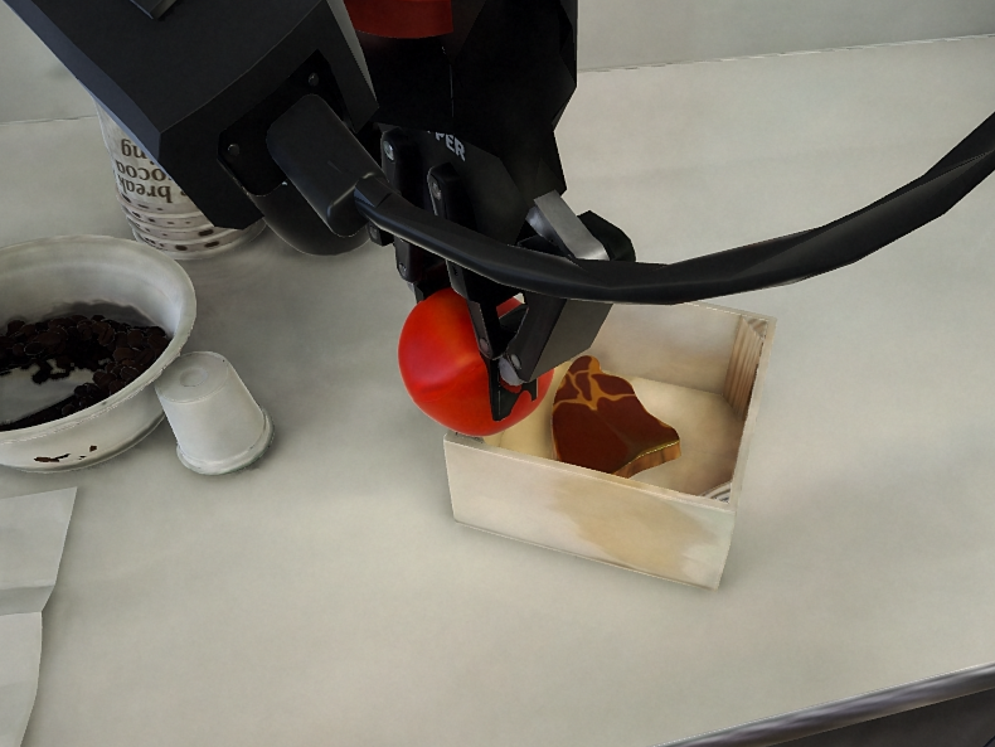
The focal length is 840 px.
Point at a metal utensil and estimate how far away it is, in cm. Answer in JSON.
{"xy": [6, 404], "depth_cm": 41.2}
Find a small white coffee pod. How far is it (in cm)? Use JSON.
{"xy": [224, 406], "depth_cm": 41.0}
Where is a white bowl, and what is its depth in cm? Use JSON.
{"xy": [27, 291], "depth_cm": 46.6}
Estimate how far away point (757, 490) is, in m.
0.440
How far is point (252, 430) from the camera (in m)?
0.432
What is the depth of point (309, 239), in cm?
53.0
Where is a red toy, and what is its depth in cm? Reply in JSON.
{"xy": [445, 379], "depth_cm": 30.5}
